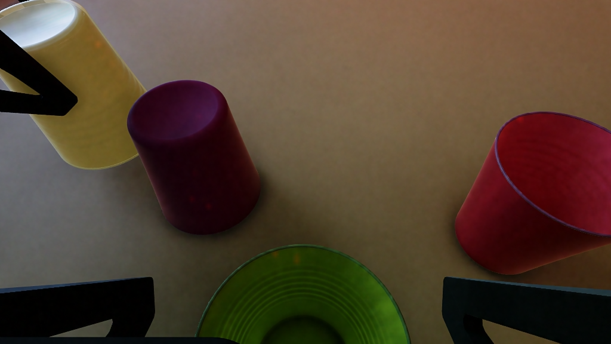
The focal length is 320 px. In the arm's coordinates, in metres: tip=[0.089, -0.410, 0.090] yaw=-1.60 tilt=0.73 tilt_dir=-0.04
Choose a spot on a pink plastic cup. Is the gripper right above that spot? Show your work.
Pink plastic cup: at (513, 221)
Where the gripper would land: (300, 338)
Gap right in the picture ≈ 0.108 m
Gap up in the picture ≈ 0.044 m
Picture right, in the arm's axes = (cos(yaw), sin(yaw)) = (cos(-1.60), sin(-1.60)) = (-0.029, -1.000)
Picture up, in the arm's axes = (-sin(yaw), cos(yaw)) = (1.000, -0.029)
Move = gap right × picture right + gap up × picture up = 0.108 × (-0.029, -1.000) + 0.044 × (1.000, -0.029) = (0.041, -0.109) m
Goal = tip + move = (0.089, -0.410) + (0.041, -0.109) = (0.130, -0.519) m
Length of the move = √(0.041² + (-0.109)²) = 0.116 m
Lined up (within 0.02 m)? 0.116 ≥ 0.02, so no
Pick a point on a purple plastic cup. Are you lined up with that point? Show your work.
Purple plastic cup: at (186, 132)
Where the gripper would land: (300, 338)
Gap right in the picture ≈ -0.062 m
Gap up in the picture ≈ 0.086 m
Picture right, in the arm's axes = (cos(yaw), sin(yaw)) = (cos(-1.60), sin(-1.60)) = (-0.029, -1.000)
Picture up, in the arm's axes = (-sin(yaw), cos(yaw)) = (1.000, -0.029)
Move = gap right × picture right + gap up × picture up = -0.062 × (-0.029, -1.000) + 0.086 × (1.000, -0.029) = (0.088, 0.060) m
Goal = tip + move = (0.089, -0.410) + (0.088, 0.060) = (0.177, -0.350) m
Length of the move = √(0.088² + 0.060²) = 0.107 m
Lined up (within 0.02 m)? 0.107 ≥ 0.02, so no
